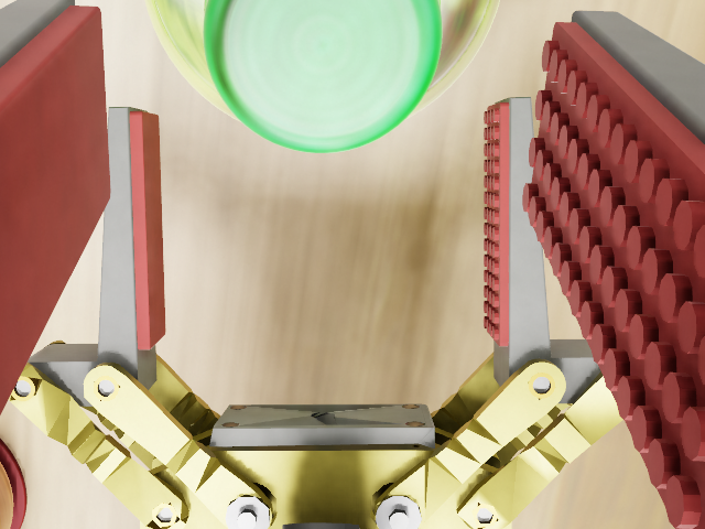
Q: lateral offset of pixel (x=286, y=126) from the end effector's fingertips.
left 0.4 cm
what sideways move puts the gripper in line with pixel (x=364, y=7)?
right 0.5 cm
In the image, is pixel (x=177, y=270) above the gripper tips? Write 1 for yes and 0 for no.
0
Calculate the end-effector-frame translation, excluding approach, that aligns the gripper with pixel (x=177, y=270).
left 4.9 cm, down 12.6 cm
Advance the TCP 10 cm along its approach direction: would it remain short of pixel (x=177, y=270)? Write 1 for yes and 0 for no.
1
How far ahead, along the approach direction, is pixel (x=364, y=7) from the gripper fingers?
1.7 cm
